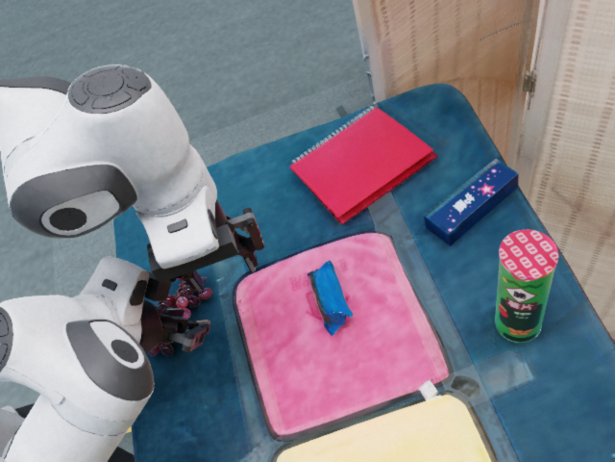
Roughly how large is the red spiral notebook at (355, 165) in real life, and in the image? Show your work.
Real span: about 21.7 cm
Endpoints: (314, 195), (406, 129)
Apparent span = sqrt((406 - 314)^2 + (195 - 129)^2) = 113 px
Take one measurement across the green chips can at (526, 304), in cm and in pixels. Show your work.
Real span: about 6.5 cm
Endpoints: (496, 299), (545, 308)
Apparent span = sqrt((545 - 496)^2 + (308 - 299)^2) = 50 px
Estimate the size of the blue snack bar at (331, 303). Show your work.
Real span: about 10.2 cm
Endpoints: (318, 268), (340, 326)
Apparent span = sqrt((340 - 318)^2 + (326 - 268)^2) = 62 px
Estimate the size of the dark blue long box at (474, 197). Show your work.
Real span: about 17.1 cm
Endpoints: (433, 233), (510, 168)
Apparent span = sqrt((510 - 433)^2 + (233 - 168)^2) = 101 px
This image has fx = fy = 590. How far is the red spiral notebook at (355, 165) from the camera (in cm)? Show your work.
Distance from the camera = focal length * real span / apparent span = 590 * 21.7 / 113 = 113.3 cm
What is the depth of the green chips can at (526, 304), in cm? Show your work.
Distance from the camera = focal length * real span / apparent span = 590 * 6.5 / 50 = 76.7 cm
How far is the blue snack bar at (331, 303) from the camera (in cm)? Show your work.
Distance from the camera = focal length * real span / apparent span = 590 * 10.2 / 62 = 97.1 cm
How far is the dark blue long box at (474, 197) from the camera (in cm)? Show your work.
Distance from the camera = focal length * real span / apparent span = 590 * 17.1 / 101 = 99.9 cm
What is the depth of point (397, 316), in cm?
92.0
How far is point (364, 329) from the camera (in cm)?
92.0
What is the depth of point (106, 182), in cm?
53.5
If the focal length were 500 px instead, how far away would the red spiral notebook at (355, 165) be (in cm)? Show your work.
Distance from the camera = focal length * real span / apparent span = 500 * 21.7 / 113 = 96.0 cm
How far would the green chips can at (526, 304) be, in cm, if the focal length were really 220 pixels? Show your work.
Distance from the camera = focal length * real span / apparent span = 220 * 6.5 / 50 = 28.6 cm
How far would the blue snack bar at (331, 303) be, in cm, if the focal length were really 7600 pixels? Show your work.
Distance from the camera = focal length * real span / apparent span = 7600 * 10.2 / 62 = 1250.3 cm
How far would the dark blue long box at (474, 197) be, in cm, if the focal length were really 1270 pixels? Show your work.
Distance from the camera = focal length * real span / apparent span = 1270 * 17.1 / 101 = 215.0 cm
